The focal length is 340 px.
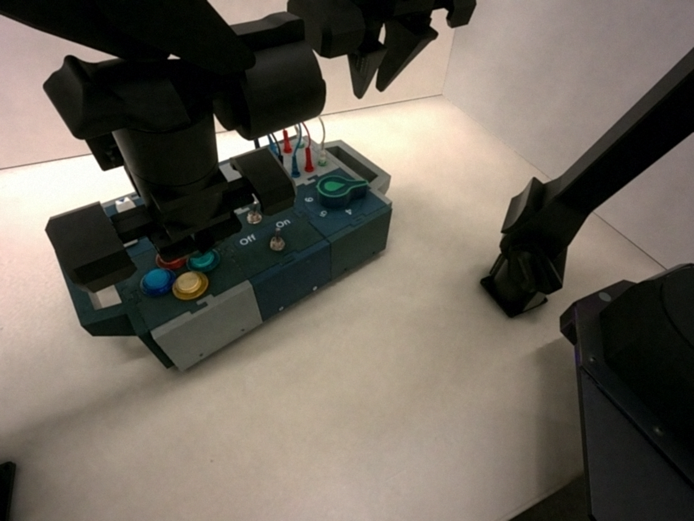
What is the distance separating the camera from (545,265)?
1.189 feet

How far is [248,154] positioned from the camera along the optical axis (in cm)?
31.3

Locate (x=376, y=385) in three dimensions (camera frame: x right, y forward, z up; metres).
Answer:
(0.033, 0.378, -0.137)

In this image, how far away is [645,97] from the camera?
0.274 m

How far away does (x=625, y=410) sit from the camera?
10.31 inches

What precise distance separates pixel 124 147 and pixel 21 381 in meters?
0.340

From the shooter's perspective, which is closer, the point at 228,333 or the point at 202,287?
the point at 202,287

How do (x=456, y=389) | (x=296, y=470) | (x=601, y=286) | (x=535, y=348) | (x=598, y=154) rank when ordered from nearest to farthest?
1. (x=598, y=154)
2. (x=296, y=470)
3. (x=456, y=389)
4. (x=535, y=348)
5. (x=601, y=286)

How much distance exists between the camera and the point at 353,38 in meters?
0.277

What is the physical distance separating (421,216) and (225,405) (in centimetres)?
39.0

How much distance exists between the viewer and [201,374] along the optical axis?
0.378 meters

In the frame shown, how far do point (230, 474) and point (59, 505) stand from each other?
0.474ft

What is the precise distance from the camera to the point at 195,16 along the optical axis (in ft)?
0.502

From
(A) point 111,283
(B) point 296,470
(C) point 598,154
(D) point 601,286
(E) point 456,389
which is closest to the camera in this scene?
(A) point 111,283

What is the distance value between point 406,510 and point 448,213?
41.6 centimetres

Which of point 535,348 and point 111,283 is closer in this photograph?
point 111,283

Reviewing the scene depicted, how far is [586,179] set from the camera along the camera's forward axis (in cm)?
30.8

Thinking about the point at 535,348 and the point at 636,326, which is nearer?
the point at 636,326

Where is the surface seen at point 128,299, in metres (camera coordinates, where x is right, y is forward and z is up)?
(-0.214, 0.336, -0.038)

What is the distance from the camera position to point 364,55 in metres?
0.301

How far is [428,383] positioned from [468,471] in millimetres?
87

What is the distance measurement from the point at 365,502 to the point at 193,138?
0.325 meters

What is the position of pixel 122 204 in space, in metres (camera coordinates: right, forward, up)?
(-0.264, 0.403, 0.065)
